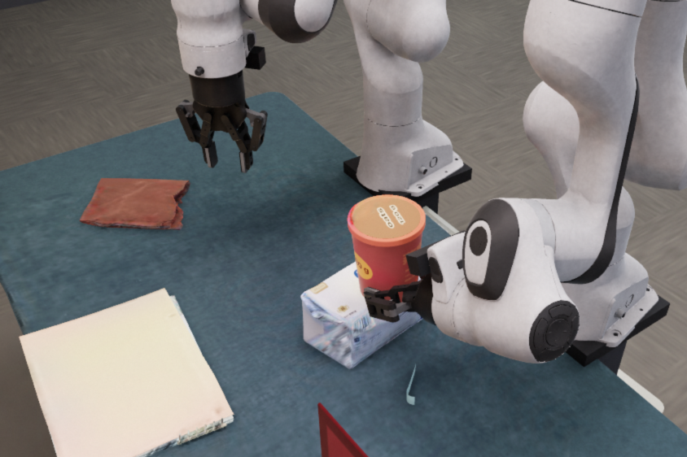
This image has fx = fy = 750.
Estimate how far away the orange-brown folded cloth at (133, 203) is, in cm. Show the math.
Actual size: about 16.9 cm
Edge pixels: (89, 201), (177, 205)
Size in the image = sqrt((177 - 89)^2 + (205 - 201)^2) = 88 px
Depth = focal length * actual size / size in the image = 750 * 16.9 / 88 = 144.0 cm
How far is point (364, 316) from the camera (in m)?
1.097
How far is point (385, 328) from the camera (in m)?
1.143
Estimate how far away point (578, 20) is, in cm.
69.9
